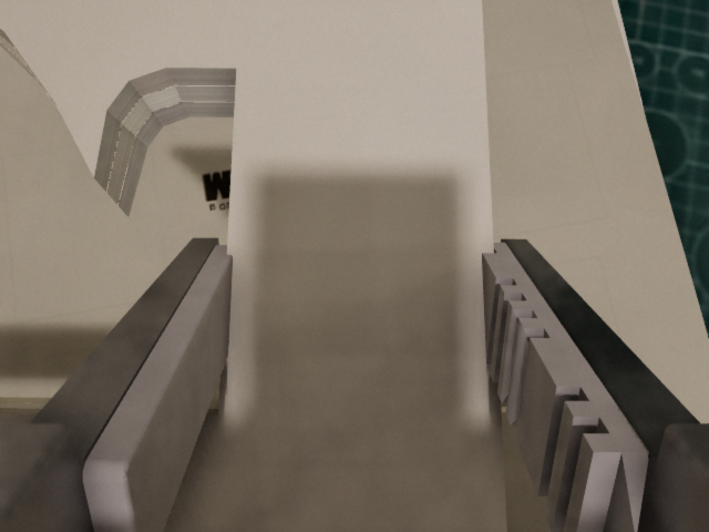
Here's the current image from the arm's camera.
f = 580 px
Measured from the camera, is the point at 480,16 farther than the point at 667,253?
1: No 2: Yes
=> 1
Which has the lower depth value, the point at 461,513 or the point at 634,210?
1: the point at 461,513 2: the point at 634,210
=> 1
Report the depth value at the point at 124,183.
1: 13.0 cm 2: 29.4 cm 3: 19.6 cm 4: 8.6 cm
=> 4
